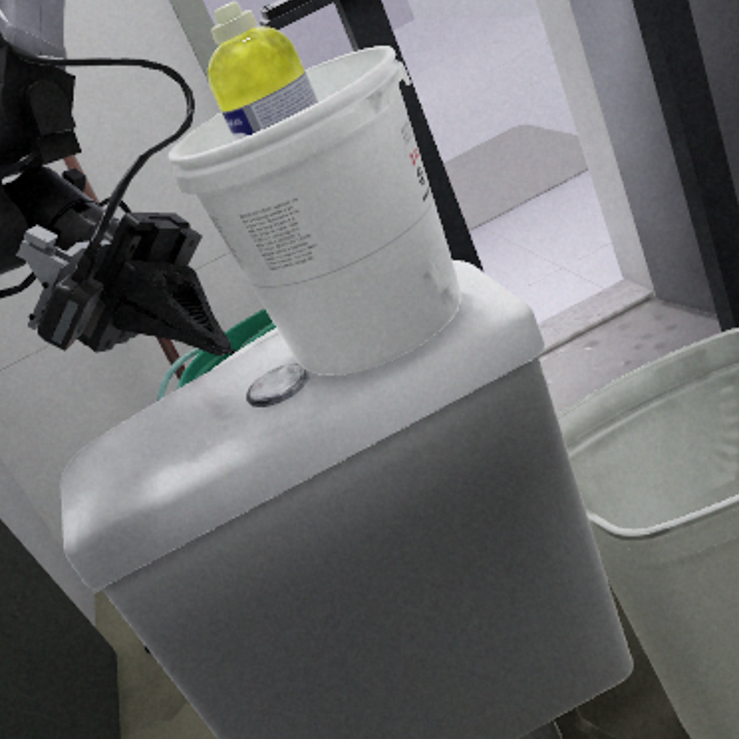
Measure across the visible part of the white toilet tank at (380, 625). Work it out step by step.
True size ≈ 32.4 cm
Edges: (203, 720), (587, 516)
Apparent size = √((587 - 203)² + (720 - 516)²) = 435 px
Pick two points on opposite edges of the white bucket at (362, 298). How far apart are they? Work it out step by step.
True size ≈ 13.7 cm
Edges: (240, 269), (426, 176)
Apparent size = √((426 - 240)² + (269 - 176)²) = 208 px
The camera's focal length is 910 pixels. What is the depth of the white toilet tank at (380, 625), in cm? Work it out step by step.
Distance = focal length × true size / apparent size = 910 × 32.4 / 435 = 67.8 cm
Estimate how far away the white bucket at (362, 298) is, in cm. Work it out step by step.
Distance = focal length × true size / apparent size = 910 × 13.7 / 208 = 59.9 cm
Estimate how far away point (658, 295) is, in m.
2.030
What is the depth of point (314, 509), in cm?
62.4
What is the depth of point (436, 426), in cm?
62.1
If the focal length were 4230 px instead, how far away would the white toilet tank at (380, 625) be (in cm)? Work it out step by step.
Distance = focal length × true size / apparent size = 4230 × 32.4 / 435 = 315.1 cm
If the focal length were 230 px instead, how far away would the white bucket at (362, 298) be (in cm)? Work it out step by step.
Distance = focal length × true size / apparent size = 230 × 13.7 / 208 = 15.1 cm
